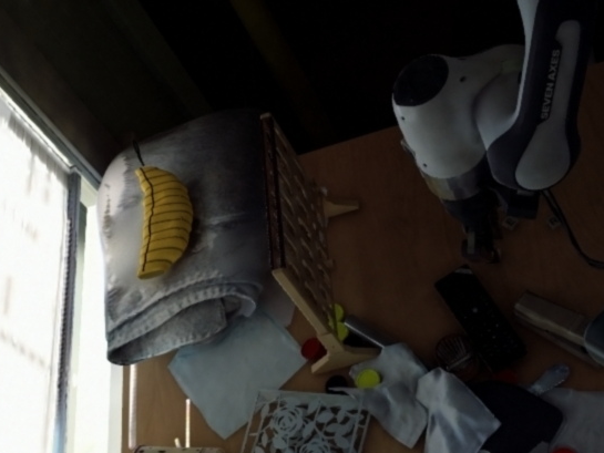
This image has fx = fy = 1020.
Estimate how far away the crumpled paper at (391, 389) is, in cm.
132.3
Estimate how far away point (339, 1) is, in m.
2.894
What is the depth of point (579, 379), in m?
1.285
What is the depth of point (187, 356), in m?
1.482
